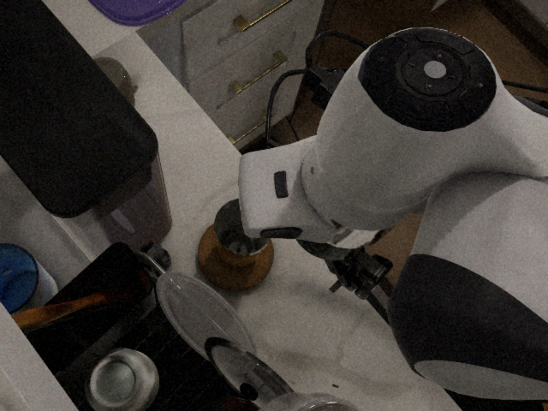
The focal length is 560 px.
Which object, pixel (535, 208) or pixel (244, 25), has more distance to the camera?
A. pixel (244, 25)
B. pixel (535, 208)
A
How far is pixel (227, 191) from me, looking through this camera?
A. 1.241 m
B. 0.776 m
B
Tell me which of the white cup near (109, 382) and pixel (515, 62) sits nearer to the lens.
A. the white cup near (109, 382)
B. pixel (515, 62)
A
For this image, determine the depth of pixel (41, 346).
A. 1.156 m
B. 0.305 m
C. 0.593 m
C
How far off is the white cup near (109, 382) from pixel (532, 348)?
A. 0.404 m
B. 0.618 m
A
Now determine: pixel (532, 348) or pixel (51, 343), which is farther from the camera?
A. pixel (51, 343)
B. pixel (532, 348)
A
